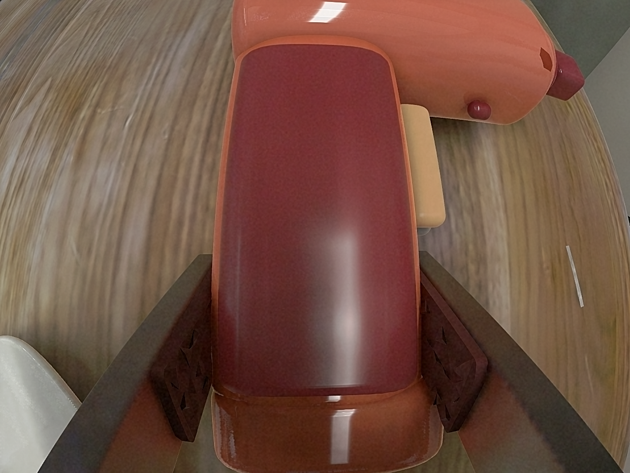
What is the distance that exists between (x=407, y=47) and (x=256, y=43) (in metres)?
0.038

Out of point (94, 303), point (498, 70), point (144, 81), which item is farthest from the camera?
point (144, 81)

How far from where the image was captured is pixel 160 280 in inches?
3.95

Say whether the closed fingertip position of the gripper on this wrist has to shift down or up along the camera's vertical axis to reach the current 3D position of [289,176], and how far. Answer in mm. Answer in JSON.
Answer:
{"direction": "up", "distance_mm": 23}

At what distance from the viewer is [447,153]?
0.390 feet

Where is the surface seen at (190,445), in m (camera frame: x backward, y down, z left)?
(-0.084, 0.072, 0.043)

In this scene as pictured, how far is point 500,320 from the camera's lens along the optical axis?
0.327ft

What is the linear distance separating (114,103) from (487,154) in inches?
7.08

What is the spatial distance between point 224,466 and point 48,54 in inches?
10.87

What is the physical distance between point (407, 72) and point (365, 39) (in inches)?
0.60

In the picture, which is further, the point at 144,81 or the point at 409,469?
the point at 144,81

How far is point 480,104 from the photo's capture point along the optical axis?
8.0 cm

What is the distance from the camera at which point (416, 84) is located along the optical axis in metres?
0.077

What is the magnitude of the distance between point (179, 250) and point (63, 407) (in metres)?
0.070

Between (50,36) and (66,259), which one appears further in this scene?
(50,36)

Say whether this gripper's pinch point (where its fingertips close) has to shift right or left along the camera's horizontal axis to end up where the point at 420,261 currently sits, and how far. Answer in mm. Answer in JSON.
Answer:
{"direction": "right", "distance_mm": 24}

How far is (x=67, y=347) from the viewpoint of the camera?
90mm

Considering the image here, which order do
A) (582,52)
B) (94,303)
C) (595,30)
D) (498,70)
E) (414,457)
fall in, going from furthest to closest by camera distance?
(582,52)
(595,30)
(94,303)
(498,70)
(414,457)

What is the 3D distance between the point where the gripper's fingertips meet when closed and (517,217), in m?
0.096

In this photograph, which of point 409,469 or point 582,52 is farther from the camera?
point 582,52

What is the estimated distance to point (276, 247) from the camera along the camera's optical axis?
51mm

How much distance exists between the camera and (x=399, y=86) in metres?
0.078

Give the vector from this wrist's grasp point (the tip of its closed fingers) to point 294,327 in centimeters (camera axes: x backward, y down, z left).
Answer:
(2.6, 0.2, 0.3)

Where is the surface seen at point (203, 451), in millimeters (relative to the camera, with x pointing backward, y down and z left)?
(-84, 74, 38)

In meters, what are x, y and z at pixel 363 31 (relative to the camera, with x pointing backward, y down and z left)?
(-0.064, -0.050, -0.012)

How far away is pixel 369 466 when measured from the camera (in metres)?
0.044

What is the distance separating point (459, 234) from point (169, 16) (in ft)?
0.665
